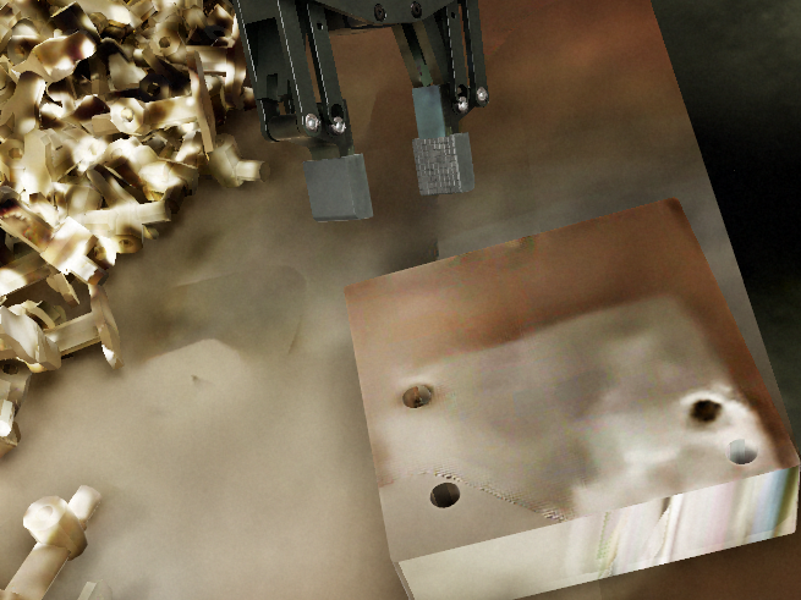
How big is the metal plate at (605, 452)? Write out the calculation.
Physical size ≈ 11.3 cm
Edges: (371, 451), (753, 360)
Apparent size = √((753 - 371)² + (451 - 360)²) = 393 px
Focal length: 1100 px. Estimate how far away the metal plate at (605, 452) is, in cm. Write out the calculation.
Distance = focal length · physical size / apparent size = 1100 · 11.3 / 393 = 31.6 cm
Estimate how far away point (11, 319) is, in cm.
37.3
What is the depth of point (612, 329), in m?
0.33
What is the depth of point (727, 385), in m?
0.31
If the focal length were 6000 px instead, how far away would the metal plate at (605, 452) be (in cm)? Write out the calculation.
Distance = focal length · physical size / apparent size = 6000 · 11.3 / 393 = 172.5 cm
